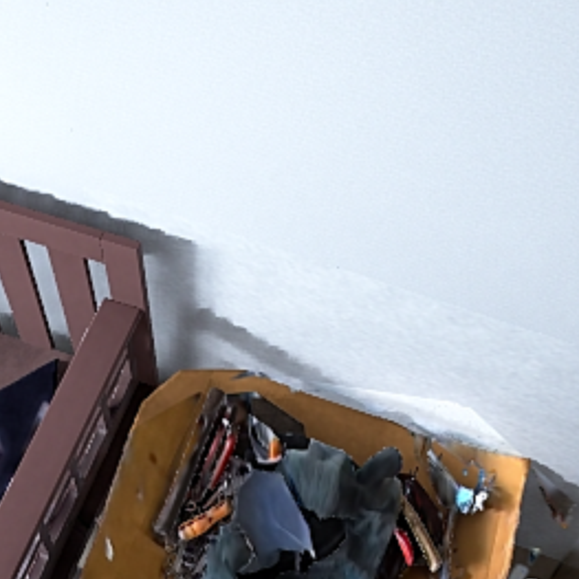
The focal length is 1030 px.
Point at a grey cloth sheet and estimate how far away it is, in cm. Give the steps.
Location: (280, 529)
Edge pixels: (253, 468), (277, 561)
Span in the image = sqrt((277 - 253)^2 + (561 - 468)^2) = 96 px
Real span: about 18.2 cm
Depth = focal length * real span / span in the image = 1030 * 18.2 / 96 = 195.3 cm
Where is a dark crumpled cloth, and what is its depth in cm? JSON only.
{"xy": [379, 503], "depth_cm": 195.7}
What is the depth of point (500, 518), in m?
2.03
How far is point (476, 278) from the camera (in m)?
1.66
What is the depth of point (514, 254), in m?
1.58
